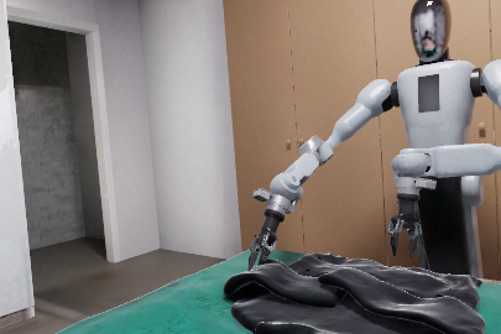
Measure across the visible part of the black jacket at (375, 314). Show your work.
Actual span ~ 61.5 cm
Opposite edges: (222, 290), (484, 332)
Span in the image = sqrt((484 - 222)**2 + (332 - 290)**2) = 265 px
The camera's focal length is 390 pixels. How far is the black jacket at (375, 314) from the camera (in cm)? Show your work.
Distance = focal length * actual span / span in the image = 390 * 61.5 / 265 = 90.5 cm
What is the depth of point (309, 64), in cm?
226.4
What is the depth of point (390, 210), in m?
2.052
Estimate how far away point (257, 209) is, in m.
2.604
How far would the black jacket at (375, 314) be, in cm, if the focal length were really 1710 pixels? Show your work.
Distance = focal length * actual span / span in the image = 1710 * 61.5 / 265 = 396.8 cm
